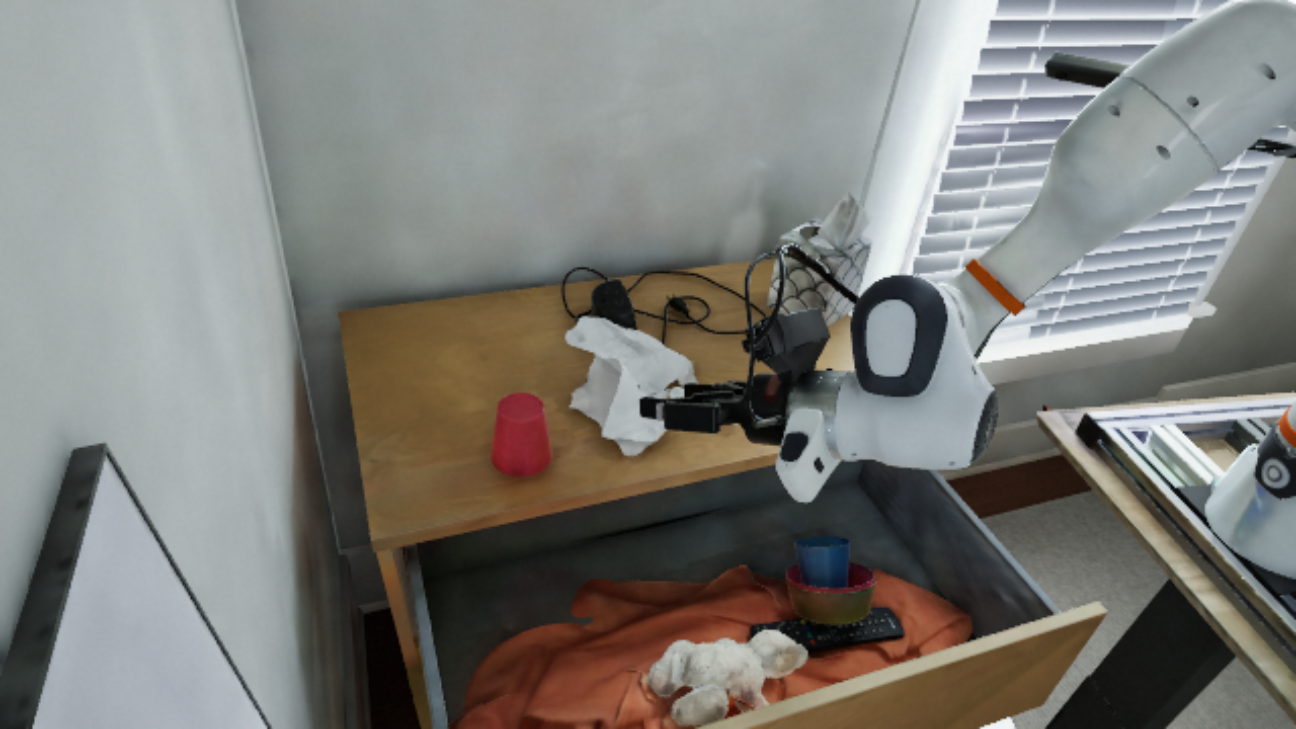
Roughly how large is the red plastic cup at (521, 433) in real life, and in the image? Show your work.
Real size ≈ 10.2 cm
Opposite edges: (521, 392), (521, 475)
Size in pixels = 475 - 392 = 83 px
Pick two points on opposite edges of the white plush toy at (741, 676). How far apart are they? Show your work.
Real size ≈ 18.2 cm
Opposite edges: (652, 687), (795, 670)
Size in pixels = √((795 - 652)² + (687 - 670)²) = 144 px
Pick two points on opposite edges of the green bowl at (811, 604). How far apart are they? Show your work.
Real size ≈ 10.3 cm
Opposite edges: (791, 601), (870, 603)
Size in pixels = √((870 - 791)² + (603 - 601)²) = 79 px
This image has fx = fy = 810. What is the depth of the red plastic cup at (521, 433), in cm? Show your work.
Distance = focal length × real size / size in pixels = 810 × 10.2 / 83 = 99.5 cm
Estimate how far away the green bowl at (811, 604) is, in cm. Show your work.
Distance = focal length × real size / size in pixels = 810 × 10.3 / 79 = 105.6 cm
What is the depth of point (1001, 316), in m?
0.799
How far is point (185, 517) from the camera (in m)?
0.489
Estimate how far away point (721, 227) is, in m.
1.445
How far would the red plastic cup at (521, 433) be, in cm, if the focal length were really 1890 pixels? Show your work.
Distance = focal length × real size / size in pixels = 1890 × 10.2 / 83 = 232.3 cm
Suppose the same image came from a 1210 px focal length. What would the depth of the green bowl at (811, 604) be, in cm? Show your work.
Distance = focal length × real size / size in pixels = 1210 × 10.3 / 79 = 157.8 cm
